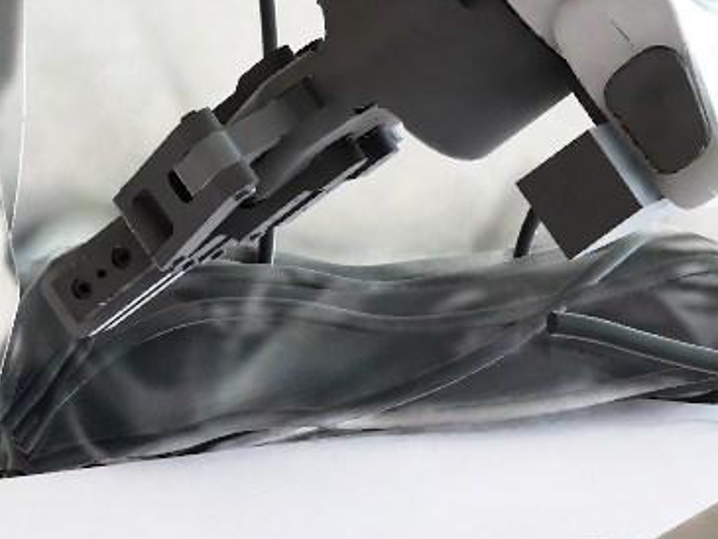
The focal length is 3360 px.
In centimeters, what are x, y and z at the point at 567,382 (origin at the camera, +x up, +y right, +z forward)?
(-3.9, 7.1, 115.3)

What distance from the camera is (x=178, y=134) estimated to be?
0.897 m

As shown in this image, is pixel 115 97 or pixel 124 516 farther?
pixel 115 97

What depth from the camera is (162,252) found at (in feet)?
3.053

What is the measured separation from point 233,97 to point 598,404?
291mm

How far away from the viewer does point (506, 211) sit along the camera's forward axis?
47.34 inches

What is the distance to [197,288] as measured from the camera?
107.4 centimetres

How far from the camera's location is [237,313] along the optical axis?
107.3cm

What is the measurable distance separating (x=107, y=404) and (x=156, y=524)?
7.8cm

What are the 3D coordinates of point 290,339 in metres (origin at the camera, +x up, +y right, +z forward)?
(-0.023, -0.022, 1.088)

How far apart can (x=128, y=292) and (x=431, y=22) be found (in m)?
0.134

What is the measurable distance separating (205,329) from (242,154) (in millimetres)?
178

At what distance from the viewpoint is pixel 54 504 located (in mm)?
992

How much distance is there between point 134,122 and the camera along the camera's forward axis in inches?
42.78

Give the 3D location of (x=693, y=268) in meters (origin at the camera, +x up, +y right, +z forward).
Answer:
(0.000, 0.118, 1.188)

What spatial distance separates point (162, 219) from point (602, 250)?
0.296 m

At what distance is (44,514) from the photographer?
0.980 meters

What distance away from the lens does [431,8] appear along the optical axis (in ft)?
2.926

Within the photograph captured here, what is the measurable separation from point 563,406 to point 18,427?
20.5 centimetres
